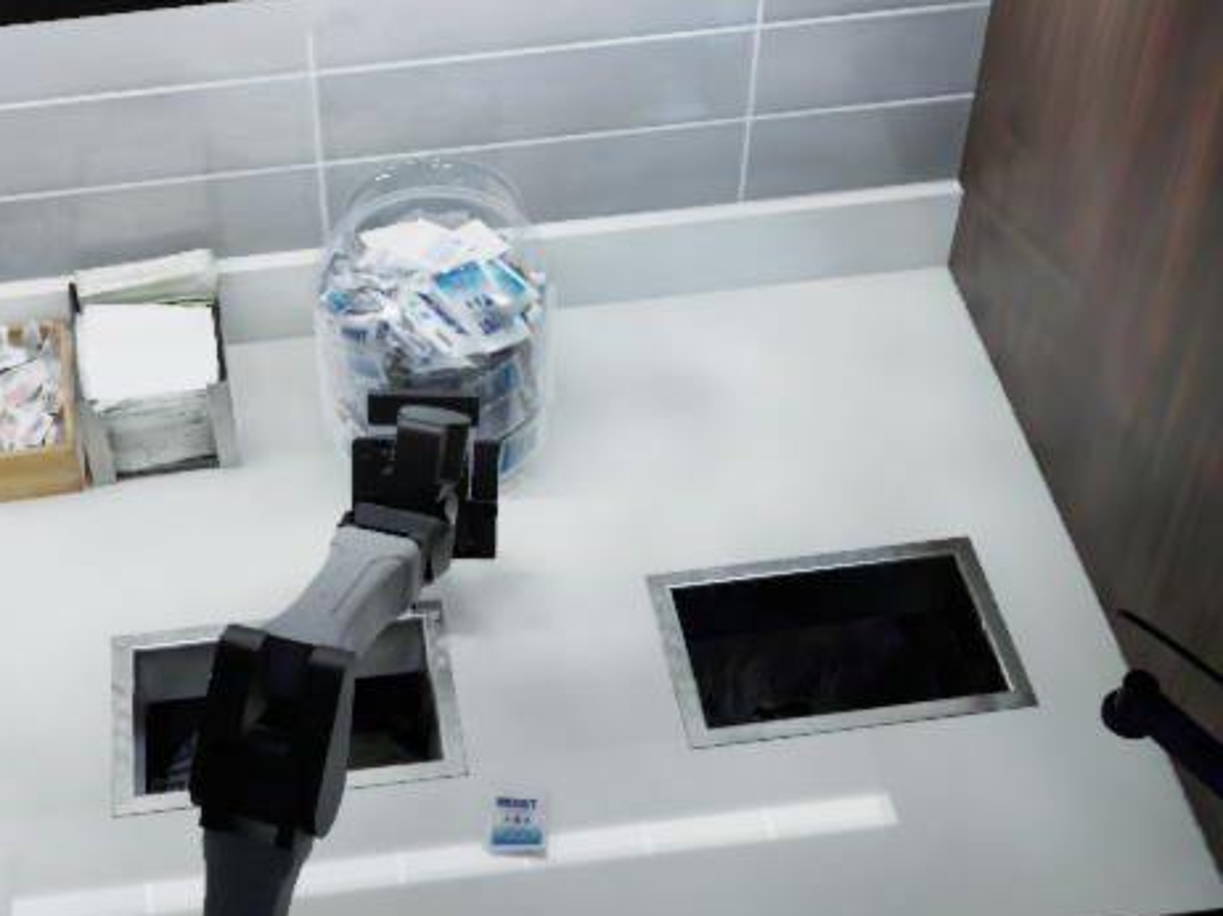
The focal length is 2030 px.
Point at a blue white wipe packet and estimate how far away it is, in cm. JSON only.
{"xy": [504, 827], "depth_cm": 161.0}
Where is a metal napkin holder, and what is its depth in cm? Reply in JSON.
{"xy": [178, 334], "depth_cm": 187.6}
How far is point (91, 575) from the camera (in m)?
1.82
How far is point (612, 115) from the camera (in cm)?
188.1
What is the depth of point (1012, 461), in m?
1.85
